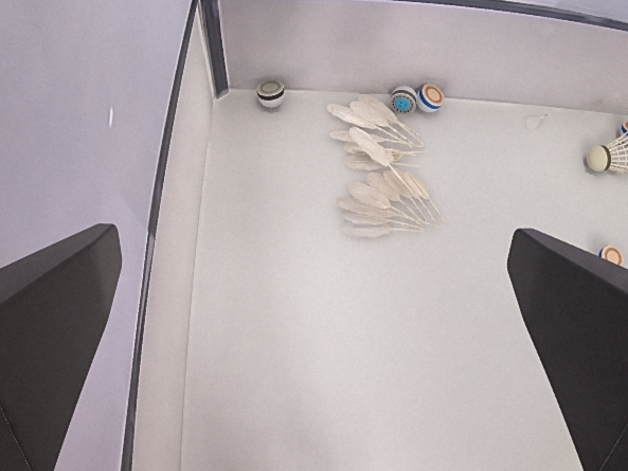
Input: From where this photo was taken, how far away is the cream shuttlecock at (x=599, y=159)? A rough figure will do.
Output: 47 centimetres
Input: Between the cream shuttlecock at (x=599, y=159) and point (x=473, y=142), what's the distance? A rough figure will do.
Output: 14 centimetres
Input: how much behind point (x=27, y=427) is point (x=179, y=286)
A rough figure will do.
Output: 31 centimetres
